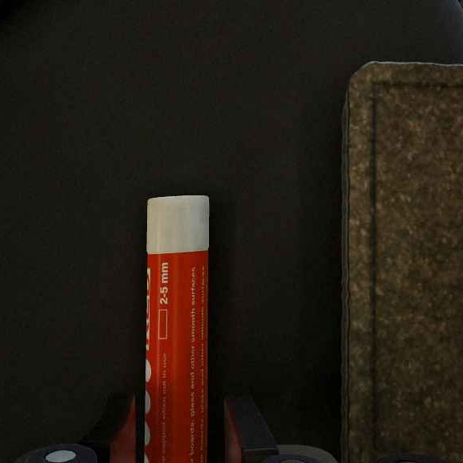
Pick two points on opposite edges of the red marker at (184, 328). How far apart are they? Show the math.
Physical size ≈ 1.8 cm
Edge pixels: (146, 328), (207, 329)
Size in pixels = √((207 - 146)² + (329 - 328)²) = 61 px
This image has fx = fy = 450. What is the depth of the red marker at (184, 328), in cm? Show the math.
Depth = focal length × physical size / size in pixels = 450 × 1.8 / 61 = 13.3 cm
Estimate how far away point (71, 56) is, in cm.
14.8
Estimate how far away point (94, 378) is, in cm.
13.8
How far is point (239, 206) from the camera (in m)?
0.144
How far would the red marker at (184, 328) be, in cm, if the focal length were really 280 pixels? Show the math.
Depth = focal length × physical size / size in pixels = 280 × 1.8 / 61 = 8.3 cm
